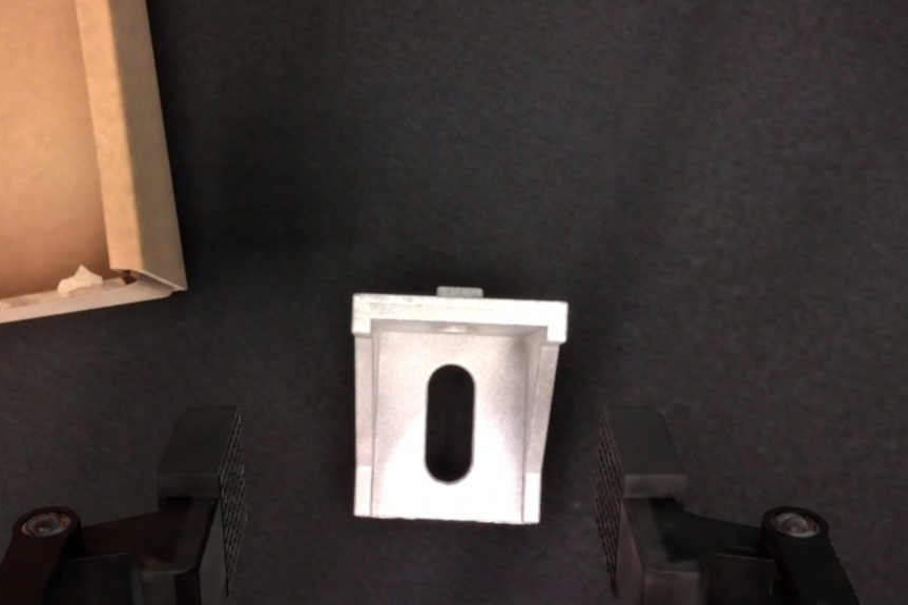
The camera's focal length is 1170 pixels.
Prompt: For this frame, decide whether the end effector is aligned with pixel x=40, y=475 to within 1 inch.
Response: nope

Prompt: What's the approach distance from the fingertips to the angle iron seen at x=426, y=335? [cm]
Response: The forward offset of the angle iron seen at x=426, y=335 from the gripper's fingertips along the gripper's axis is 6.8 centimetres.

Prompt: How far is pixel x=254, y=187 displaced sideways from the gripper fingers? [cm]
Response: The lateral shift required before the jaws line up with pixel x=254, y=187 is 3.3 centimetres left.

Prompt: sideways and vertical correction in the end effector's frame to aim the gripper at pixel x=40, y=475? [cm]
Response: To center pixel x=40, y=475 on the tool axis, the gripper moves 7.4 centimetres left and 3.6 centimetres down.

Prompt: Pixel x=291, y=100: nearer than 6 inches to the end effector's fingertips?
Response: yep

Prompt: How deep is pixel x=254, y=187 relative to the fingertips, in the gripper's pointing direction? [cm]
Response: Along the gripper's pointing direction, pixel x=254, y=187 lies ahead of the fingertips by 8.7 centimetres.

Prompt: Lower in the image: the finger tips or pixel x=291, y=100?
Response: The finger tips are lower in the image.

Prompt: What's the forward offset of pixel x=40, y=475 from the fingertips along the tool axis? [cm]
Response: Along the gripper's pointing direction, pixel x=40, y=475 lies ahead of the fingertips by 6.2 centimetres.

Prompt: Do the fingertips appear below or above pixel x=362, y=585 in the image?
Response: The fingertips appear above pixel x=362, y=585 in the image.

